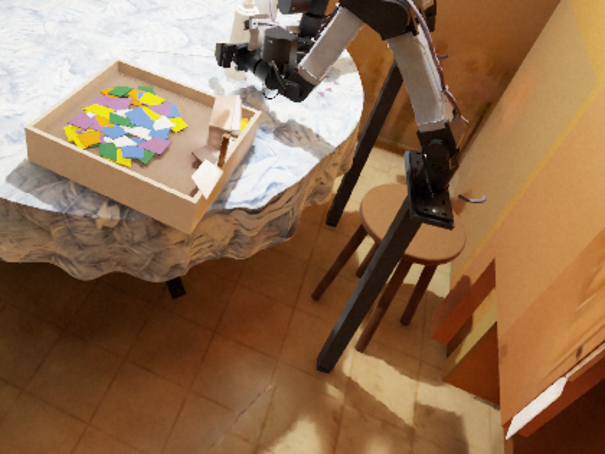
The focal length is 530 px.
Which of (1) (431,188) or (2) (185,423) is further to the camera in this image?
(2) (185,423)

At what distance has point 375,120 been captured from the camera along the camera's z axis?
1.774 metres

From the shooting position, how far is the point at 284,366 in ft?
5.482

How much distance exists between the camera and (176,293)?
65.48 inches

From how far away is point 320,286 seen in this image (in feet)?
5.970

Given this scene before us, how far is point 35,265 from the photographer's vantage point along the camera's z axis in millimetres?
1621

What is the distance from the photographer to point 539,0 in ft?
6.670

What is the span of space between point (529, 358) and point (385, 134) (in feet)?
4.785

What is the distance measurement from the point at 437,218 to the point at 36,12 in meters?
1.160

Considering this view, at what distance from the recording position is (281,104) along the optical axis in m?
1.286

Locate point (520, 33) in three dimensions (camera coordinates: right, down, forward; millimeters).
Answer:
(775, -733, 2123)

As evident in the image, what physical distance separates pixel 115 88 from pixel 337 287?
112.7 cm

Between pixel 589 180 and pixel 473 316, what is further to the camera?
pixel 473 316

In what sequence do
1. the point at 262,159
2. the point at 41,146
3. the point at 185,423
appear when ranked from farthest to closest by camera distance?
the point at 185,423 > the point at 262,159 > the point at 41,146

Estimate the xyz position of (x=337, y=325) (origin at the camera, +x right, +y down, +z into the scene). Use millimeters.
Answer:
(76, 261, 1567)

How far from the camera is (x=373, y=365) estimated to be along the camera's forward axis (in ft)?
5.815

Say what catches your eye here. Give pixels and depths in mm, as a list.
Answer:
- stool (447, 247): 1541 mm

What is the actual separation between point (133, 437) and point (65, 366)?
0.276m
